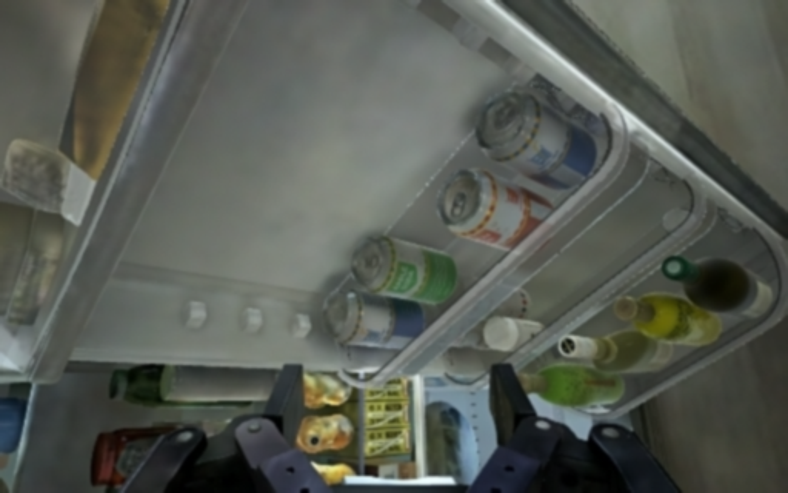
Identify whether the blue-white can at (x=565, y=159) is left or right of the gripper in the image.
Right.
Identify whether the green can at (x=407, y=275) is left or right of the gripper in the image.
Right.
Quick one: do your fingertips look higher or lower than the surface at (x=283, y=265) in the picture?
The fingertips are lower in the picture.
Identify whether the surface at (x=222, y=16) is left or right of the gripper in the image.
Left.
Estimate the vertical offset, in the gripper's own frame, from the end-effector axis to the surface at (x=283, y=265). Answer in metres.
For the arm to point straight at the surface at (x=283, y=265), its up/down shift in the gripper's own frame is 0.061 m down.
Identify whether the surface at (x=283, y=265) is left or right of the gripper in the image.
Left.
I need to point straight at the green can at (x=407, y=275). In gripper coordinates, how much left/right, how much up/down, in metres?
In gripper coordinates, pointing the fingers straight at the green can at (x=407, y=275) calls for a shift of 0.013 m right and 0.065 m down.
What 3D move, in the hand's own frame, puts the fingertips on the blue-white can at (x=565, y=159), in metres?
Shift 0.157 m right, 0.064 m up and 0.270 m forward.
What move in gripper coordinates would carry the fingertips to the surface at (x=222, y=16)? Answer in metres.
The fingertips will meet the surface at (x=222, y=16) after a gripper-frame move of 0.078 m left, 0.146 m up and 0.054 m forward.
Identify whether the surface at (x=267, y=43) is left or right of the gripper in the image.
Left.
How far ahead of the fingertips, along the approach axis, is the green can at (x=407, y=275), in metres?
Roughly 0.324 m ahead of the tips.
